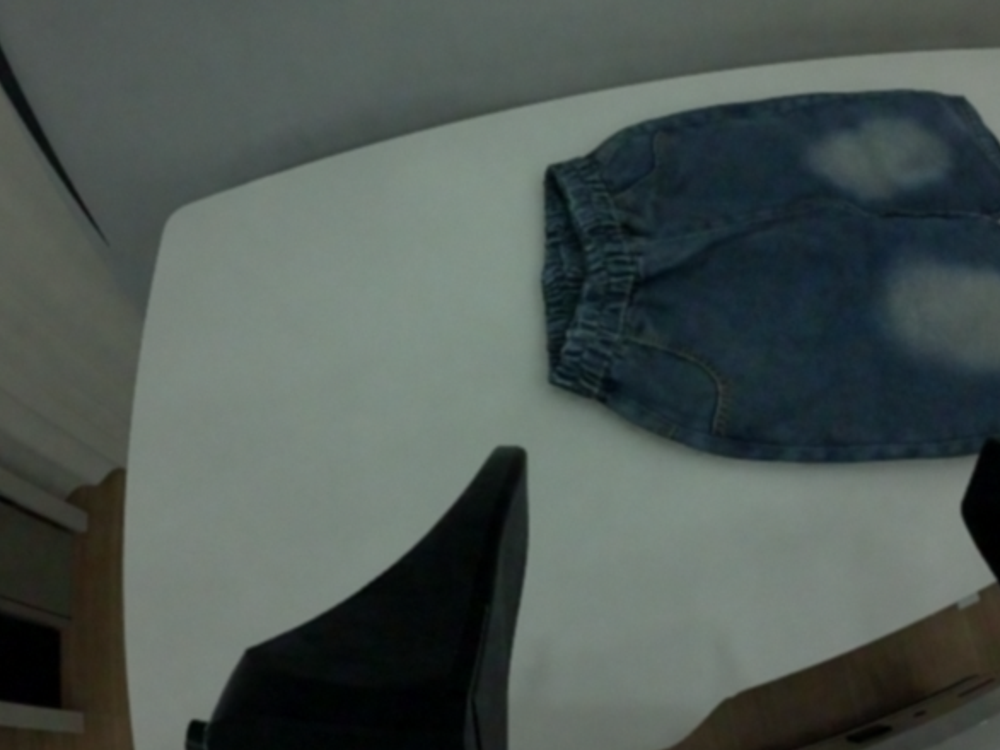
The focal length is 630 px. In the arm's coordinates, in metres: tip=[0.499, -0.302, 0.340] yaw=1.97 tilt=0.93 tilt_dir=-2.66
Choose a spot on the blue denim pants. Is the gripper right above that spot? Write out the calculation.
Blue denim pants: pixel (816, 241)
Where the gripper would land: (669, 621)
Error right in the image ~ 0.142 m
Error up in the image ~ 0.279 m
Image right, in the arm's axes = (cos(yaw), sin(yaw)) = (cos(1.97), sin(1.97)) = (-0.389, 0.921)
Image up, in the arm's axes = (-sin(yaw), cos(yaw)) = (-0.921, -0.389)
Move = error right * image right + error up * image up = 0.142 * (-0.389, 0.921) + 0.279 * (-0.921, -0.389) = (-0.312, 0.022) m
New position = tip + move = (0.499, -0.302) + (-0.312, 0.022) = (0.187, -0.280) m
Length of the move = sqrt((-0.312)**2 + 0.022**2) = 0.313 m
Lined up (within 0.02 m)? 0.313 >= 0.02, so no
